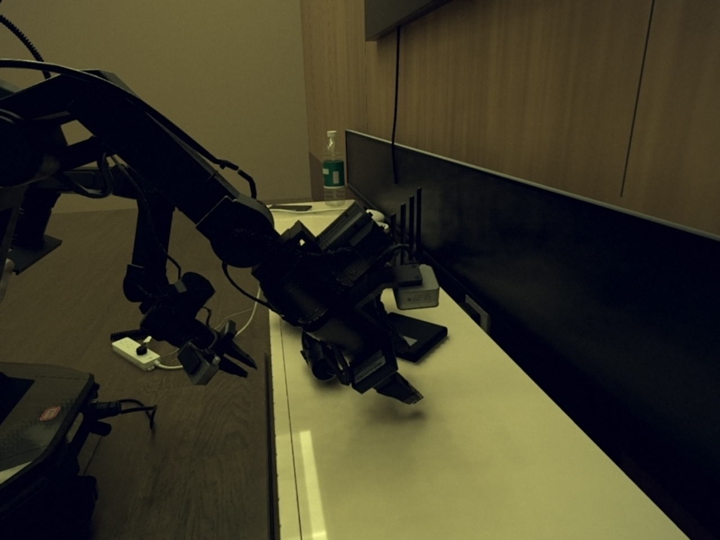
what is distance of point (557, 183) to the camera
[millimeters]

Looks like 601 millimeters.

Can you tell if point (313, 416) is closer to the camera than the clear water bottle at pixel (333, 151)? True or false?

true

Is it the white power strip at pixel (148, 363) or point (183, 504) that's farther from the camera?

It's the white power strip at pixel (148, 363).

From the camera, how far is point (636, 331), in millimeters?

It's about 451 millimeters away.

Do you think point (495, 485) or point (496, 298) is closer to the camera?

Point (495, 485) sits closer.

Tell me how far into the scene point (658, 248) sits, measured from the camera. [millimeters]

Maybe 416 millimeters.

How far are the clear water bottle at pixel (333, 151) and the white power strip at pixel (148, 363) from each other, in millimeters?

Looks like 864 millimeters.

